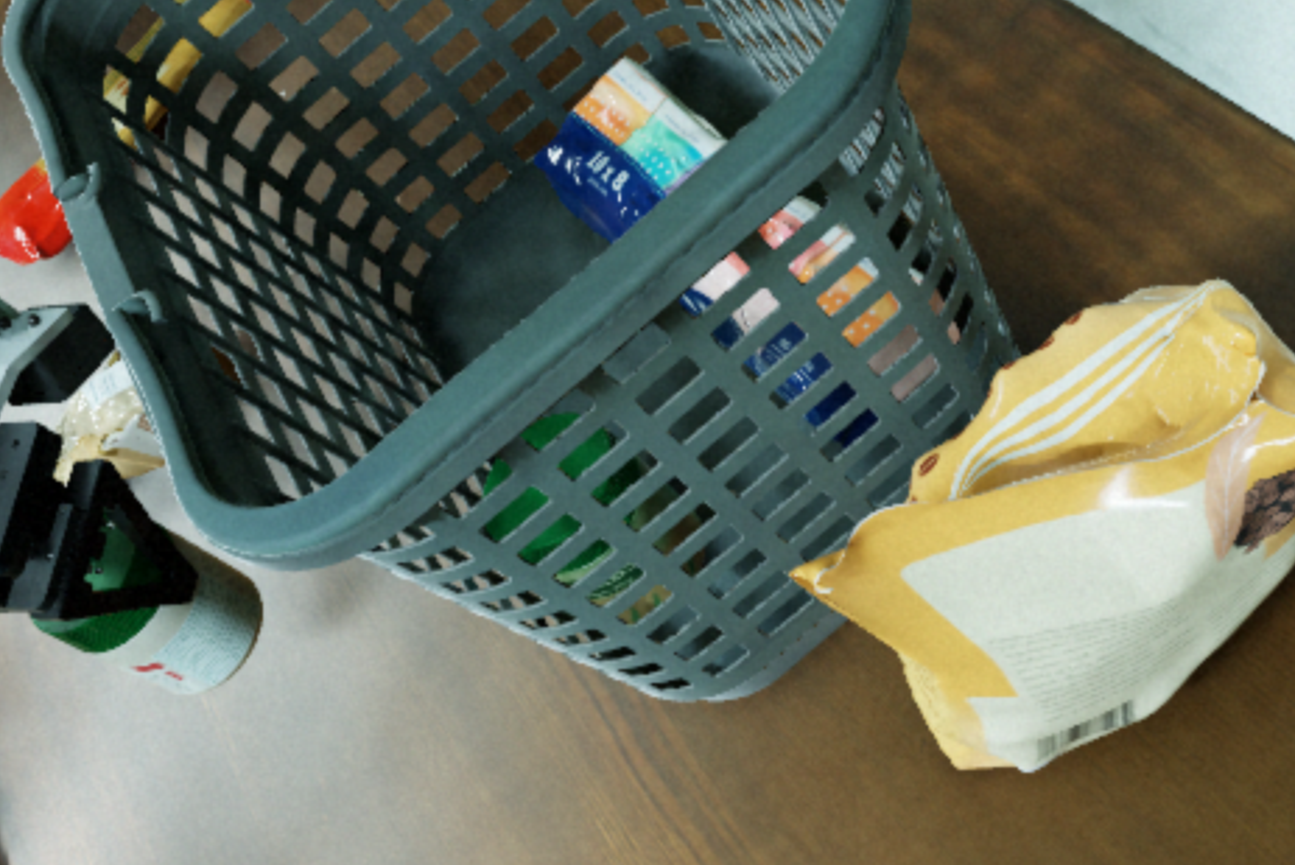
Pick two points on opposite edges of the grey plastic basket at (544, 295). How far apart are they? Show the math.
Real span ≈ 37.2 cm
Opposite edges: (106, 327), (1006, 327)
Span in the image = 1006 - 106 = 900 px
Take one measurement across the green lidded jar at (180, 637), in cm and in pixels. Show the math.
Real span ≈ 6.6 cm
Opposite edges: (152, 682), (228, 562)
Span in the image = sqrt((228 - 152)^2 + (682 - 562)^2) = 142 px
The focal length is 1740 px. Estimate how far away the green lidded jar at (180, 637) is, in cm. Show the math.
Distance = focal length * real span / span in the image = 1740 * 6.6 / 142 = 80.9 cm
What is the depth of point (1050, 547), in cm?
59.9
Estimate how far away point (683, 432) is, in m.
0.840
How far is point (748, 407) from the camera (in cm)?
62.5
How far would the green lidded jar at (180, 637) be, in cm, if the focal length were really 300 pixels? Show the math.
Distance = focal length * real span / span in the image = 300 * 6.6 / 142 = 13.9 cm
